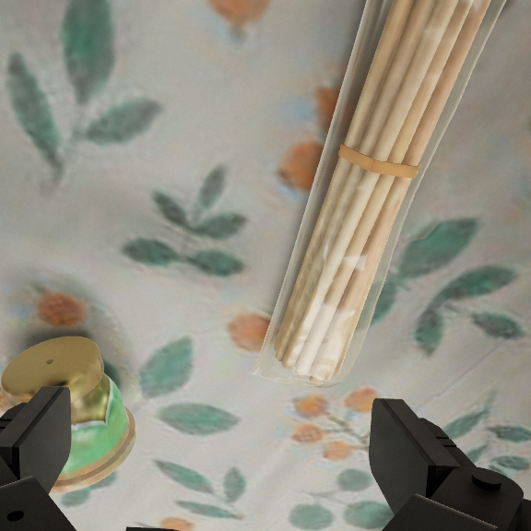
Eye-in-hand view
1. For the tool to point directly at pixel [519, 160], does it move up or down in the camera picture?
Shift up, then it points at pixel [519, 160].
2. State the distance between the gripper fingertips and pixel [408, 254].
12.9 cm from the fingertips.
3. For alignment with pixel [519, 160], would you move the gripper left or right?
Confirmed: right.
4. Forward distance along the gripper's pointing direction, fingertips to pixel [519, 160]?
That'd be 7.1 cm.
